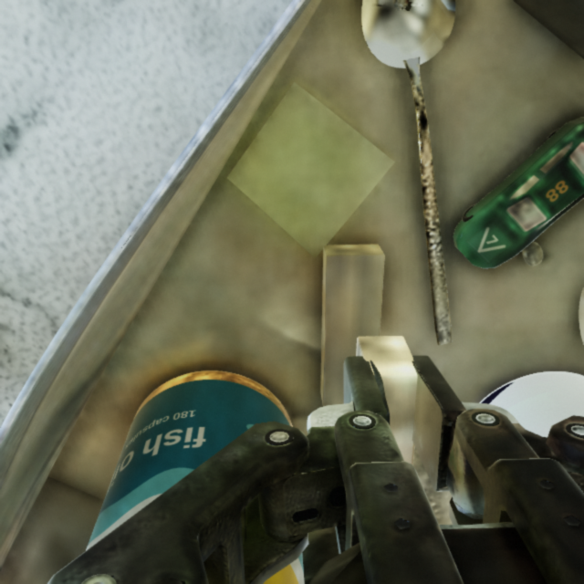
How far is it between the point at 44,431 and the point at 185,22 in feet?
0.520

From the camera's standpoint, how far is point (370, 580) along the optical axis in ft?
0.260

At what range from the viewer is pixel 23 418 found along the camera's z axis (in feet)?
0.514

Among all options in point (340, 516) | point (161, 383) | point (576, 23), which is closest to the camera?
point (340, 516)

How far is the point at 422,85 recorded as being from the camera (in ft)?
0.743

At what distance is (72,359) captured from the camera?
177 mm

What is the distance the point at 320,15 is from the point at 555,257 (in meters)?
0.146

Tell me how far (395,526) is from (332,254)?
0.162m

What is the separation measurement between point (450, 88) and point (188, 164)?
0.140 metres

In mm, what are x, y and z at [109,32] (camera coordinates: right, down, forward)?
(-69, -98, 217)

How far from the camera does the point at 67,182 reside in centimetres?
23.8

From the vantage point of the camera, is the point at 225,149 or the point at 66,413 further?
the point at 66,413

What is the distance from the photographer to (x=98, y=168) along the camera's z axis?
0.236m

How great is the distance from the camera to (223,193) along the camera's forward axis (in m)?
0.240

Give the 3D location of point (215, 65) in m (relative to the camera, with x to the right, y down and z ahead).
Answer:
(-0.030, -0.088, 0.223)

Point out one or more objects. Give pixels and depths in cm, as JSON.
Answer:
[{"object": "teaspoon", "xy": [394, 27], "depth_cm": 21.6}, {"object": "toy car", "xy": [522, 200], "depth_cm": 23.0}, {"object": "green sticky note", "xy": [303, 178], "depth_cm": 23.7}]

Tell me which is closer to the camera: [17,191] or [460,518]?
[460,518]

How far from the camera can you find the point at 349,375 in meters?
0.155
